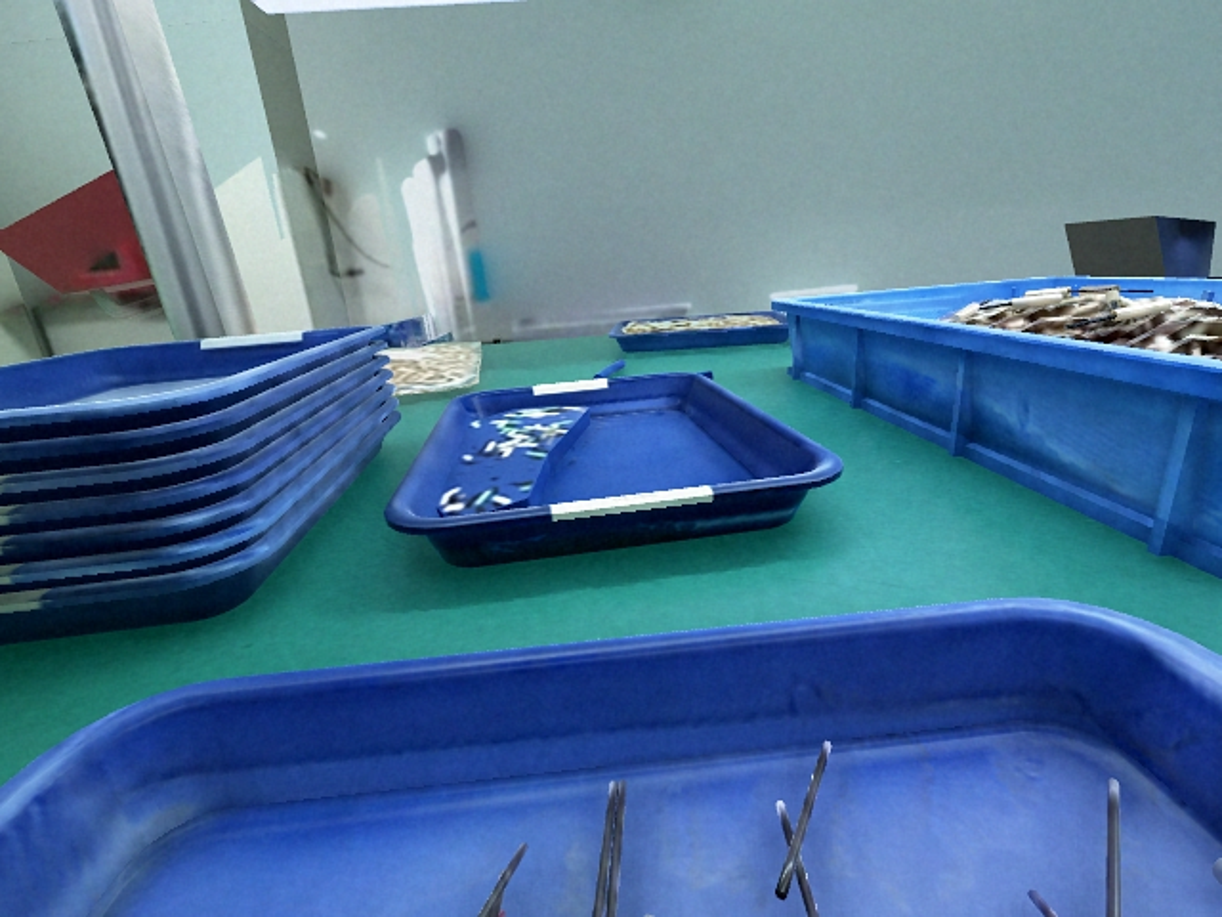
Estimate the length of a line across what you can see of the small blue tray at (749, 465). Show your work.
Actual size ≈ 16.6 cm
Edge pixels: (395, 490), (805, 436)
Size in the image = sqrt((805 - 395)^2 + (490 - 436)^2) = 414 px
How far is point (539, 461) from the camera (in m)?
0.276
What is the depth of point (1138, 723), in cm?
11.1
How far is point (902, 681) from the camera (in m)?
0.121
